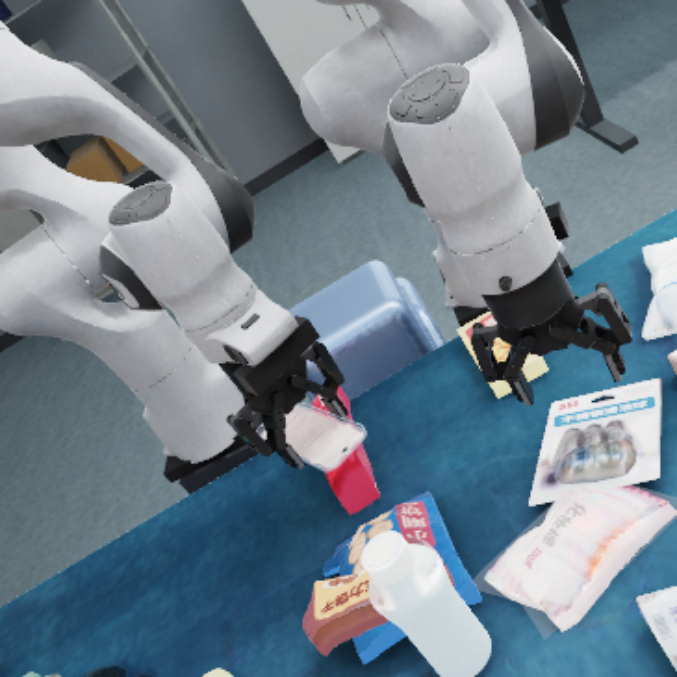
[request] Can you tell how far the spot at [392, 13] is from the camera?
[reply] 38.0 inches
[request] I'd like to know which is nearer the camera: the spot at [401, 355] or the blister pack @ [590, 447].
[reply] The blister pack @ [590, 447]
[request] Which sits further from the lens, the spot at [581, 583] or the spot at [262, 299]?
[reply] The spot at [262, 299]
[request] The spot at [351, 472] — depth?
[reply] 38.1 inches
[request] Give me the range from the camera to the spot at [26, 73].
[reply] 34.3 inches
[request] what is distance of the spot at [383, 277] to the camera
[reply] 53.6 inches
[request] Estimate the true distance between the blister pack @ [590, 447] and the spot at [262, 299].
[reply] 14.3 inches
